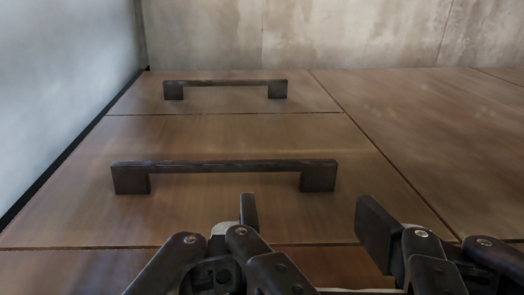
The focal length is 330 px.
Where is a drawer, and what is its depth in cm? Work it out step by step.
Location: (311, 100)
Edge pixels: (124, 93), (325, 90)
Size in the image = sqrt((325 - 124)^2 + (93 - 90)^2) = 201 px
Physical size: about 38.5 cm
Depth = focal length * physical size / size in the image = 330 * 38.5 / 201 = 63.2 cm
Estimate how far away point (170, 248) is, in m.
0.109
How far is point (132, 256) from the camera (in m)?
0.257
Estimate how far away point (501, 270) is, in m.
0.104
